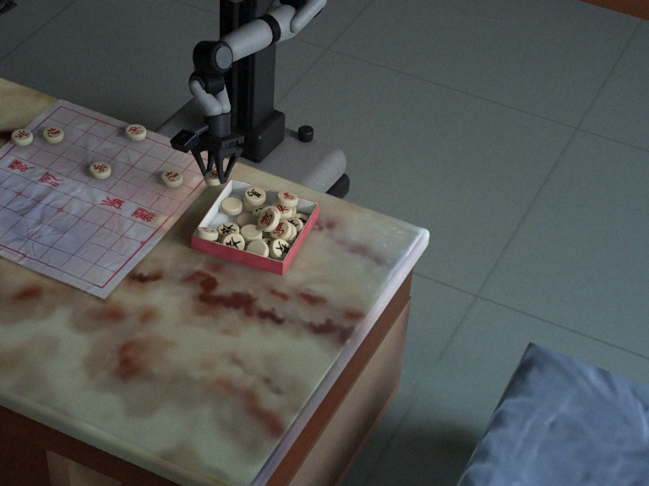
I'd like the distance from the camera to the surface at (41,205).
~282 cm
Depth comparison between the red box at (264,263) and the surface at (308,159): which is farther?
The surface at (308,159)
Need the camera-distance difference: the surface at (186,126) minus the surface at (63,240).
~78 cm
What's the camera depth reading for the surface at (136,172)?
~292 cm
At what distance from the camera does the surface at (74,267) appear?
~269 cm
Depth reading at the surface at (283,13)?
~284 cm
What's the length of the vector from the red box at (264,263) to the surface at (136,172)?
~40 cm
